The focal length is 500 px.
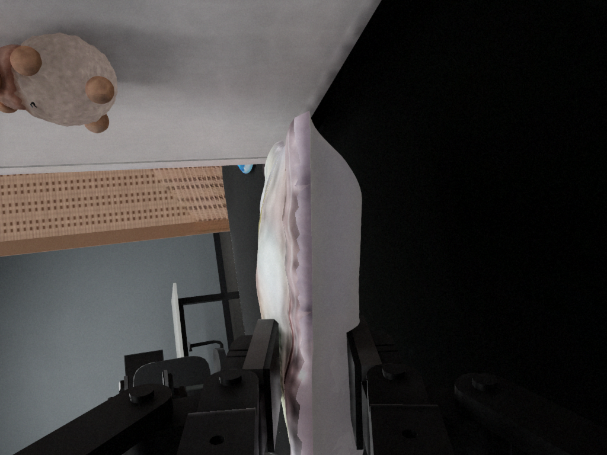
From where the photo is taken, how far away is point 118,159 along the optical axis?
492 millimetres

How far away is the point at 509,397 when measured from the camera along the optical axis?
0.099m

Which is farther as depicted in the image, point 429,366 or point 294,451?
point 429,366

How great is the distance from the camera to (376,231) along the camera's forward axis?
46.9 cm

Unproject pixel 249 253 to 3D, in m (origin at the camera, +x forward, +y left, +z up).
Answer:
(1.045, 0.113, -0.056)

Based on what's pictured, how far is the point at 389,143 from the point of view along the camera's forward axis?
43.3 cm

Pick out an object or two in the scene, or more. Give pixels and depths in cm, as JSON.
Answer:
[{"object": "white snack bag", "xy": [314, 274], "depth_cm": 12.0}]

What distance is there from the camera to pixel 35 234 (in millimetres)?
1230

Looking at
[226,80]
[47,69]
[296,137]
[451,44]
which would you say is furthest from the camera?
[226,80]

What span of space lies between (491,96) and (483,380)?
0.244 metres

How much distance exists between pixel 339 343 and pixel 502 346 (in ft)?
0.713

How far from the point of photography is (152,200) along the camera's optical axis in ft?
4.331

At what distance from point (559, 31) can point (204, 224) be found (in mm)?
1170

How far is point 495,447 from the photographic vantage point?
100 mm

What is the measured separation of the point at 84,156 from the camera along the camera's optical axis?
0.475 metres

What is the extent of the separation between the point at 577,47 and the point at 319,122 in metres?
0.333

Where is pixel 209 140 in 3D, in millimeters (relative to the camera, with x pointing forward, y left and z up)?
(484, 92, 85)

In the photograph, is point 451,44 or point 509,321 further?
point 451,44
